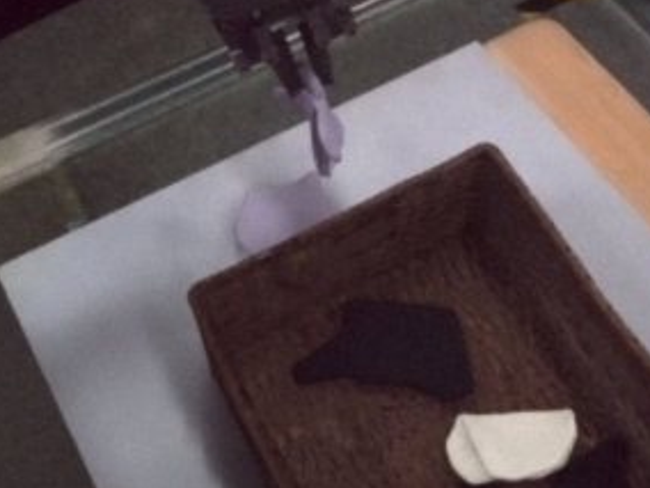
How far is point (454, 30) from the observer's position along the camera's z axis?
184.8cm

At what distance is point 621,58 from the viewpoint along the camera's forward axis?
1.783 meters

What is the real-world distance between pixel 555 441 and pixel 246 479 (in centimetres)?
23.5

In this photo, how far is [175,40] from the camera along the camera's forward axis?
188.1 centimetres

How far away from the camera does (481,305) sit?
0.823 m

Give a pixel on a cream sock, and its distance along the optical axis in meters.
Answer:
(504, 457), 0.725 meters

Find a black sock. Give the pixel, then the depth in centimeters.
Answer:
(381, 331), 79.7 centimeters

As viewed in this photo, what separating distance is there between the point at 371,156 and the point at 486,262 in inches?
6.14

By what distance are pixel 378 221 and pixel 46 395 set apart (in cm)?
89.2

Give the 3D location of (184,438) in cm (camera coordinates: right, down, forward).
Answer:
(-10.9, 15.1, 78.5)

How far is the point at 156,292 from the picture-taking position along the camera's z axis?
861 mm

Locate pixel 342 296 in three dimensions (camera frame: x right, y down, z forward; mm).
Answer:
(15, 44, 836)

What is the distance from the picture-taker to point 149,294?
86.0cm

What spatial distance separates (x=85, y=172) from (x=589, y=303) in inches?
46.62

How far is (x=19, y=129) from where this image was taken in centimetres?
178.6

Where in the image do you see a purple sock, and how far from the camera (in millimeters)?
(323, 120), 737 millimeters

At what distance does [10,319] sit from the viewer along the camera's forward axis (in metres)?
1.573
